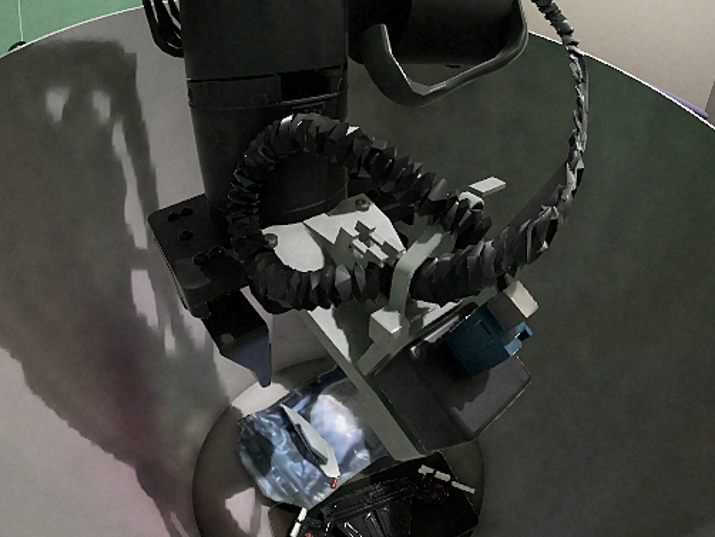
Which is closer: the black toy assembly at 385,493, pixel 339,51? pixel 339,51
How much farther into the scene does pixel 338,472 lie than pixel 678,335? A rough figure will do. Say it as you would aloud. fourteen centimetres
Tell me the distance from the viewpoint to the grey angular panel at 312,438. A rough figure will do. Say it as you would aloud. twenty-seven centimetres
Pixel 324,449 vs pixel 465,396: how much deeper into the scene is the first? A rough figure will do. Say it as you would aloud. eighteen centimetres
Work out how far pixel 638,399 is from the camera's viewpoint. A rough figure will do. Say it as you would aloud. thirteen centimetres
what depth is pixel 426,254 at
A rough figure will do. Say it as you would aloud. eight centimetres
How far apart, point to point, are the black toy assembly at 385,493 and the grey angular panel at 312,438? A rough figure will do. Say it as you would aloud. seven centimetres
